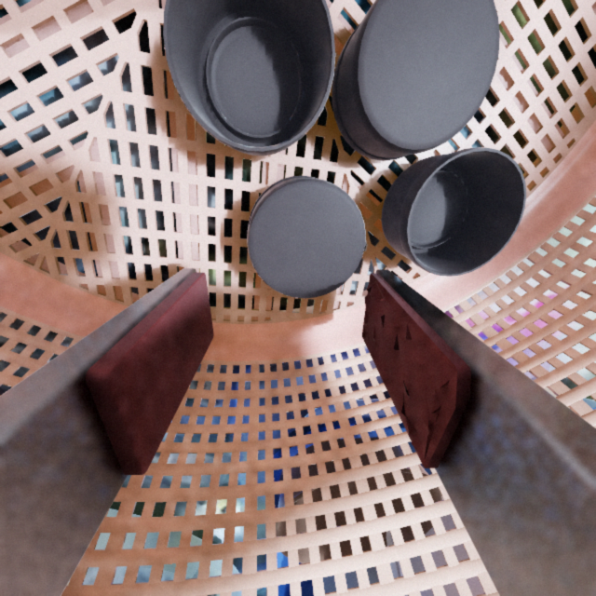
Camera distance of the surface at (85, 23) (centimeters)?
6.0 cm
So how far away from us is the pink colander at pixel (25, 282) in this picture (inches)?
3.2 in
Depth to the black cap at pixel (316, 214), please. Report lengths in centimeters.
6.5 cm
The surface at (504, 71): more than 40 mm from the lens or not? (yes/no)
yes
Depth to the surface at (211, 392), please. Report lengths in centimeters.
9.2 cm
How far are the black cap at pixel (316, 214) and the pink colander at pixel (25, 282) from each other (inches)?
3.7 in
